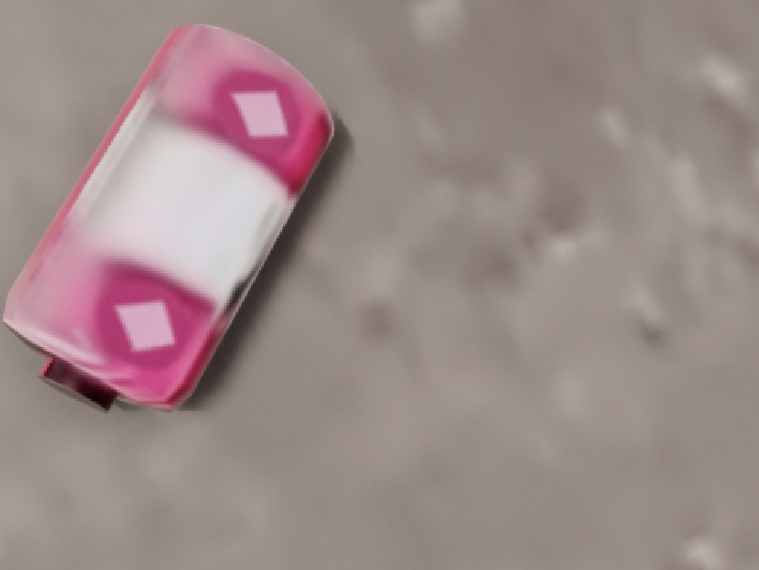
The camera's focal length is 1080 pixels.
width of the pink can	56 mm
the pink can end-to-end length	113 mm
